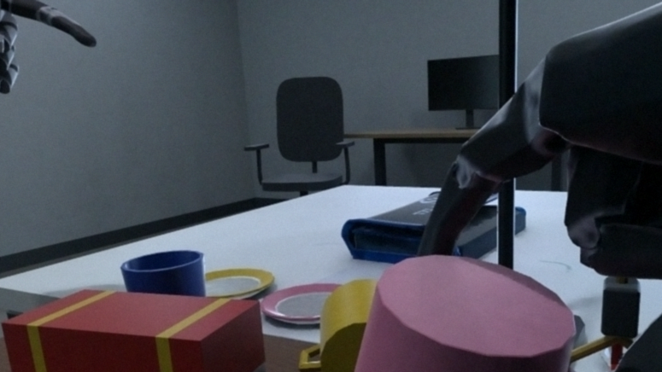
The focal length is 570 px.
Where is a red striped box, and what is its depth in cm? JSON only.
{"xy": [131, 334], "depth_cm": 30.9}
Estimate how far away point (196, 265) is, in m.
0.448
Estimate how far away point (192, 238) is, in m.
0.817
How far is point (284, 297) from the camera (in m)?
0.525
